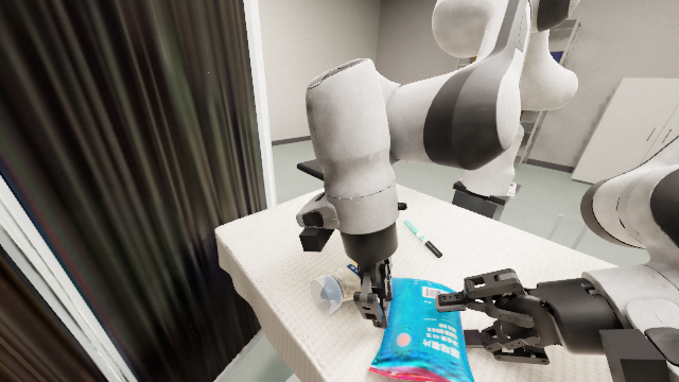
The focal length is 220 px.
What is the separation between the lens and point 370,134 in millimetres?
218

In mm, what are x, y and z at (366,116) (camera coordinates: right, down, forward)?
(26, -71, 212)

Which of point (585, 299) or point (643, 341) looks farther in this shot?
point (585, 299)

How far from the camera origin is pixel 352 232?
0.256 metres

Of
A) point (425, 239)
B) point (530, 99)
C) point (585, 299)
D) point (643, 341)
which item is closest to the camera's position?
point (643, 341)

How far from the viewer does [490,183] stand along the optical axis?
753mm

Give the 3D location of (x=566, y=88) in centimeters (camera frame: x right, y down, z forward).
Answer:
(58.4, -26.4, 57.6)

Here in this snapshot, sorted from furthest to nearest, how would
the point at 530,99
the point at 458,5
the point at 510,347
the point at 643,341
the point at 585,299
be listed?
the point at 530,99, the point at 458,5, the point at 510,347, the point at 585,299, the point at 643,341

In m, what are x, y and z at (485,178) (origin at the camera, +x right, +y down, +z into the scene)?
(0.495, -0.041, 0.759)

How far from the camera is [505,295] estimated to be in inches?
11.03

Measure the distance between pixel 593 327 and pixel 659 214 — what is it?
0.403 feet

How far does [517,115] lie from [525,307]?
8.66 inches

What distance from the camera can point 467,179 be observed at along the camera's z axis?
819 mm

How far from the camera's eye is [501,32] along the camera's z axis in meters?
0.229

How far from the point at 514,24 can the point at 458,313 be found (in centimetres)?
36.5

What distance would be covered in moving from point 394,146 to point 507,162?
66.4cm

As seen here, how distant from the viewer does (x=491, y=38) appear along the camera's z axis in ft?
0.763

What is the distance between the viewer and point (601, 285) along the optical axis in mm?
232

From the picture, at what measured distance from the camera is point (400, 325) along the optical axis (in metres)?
0.317

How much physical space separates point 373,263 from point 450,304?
125mm

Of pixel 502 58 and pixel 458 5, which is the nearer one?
pixel 502 58

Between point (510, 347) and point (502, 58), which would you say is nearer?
point (502, 58)

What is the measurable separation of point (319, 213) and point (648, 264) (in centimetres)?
35.2
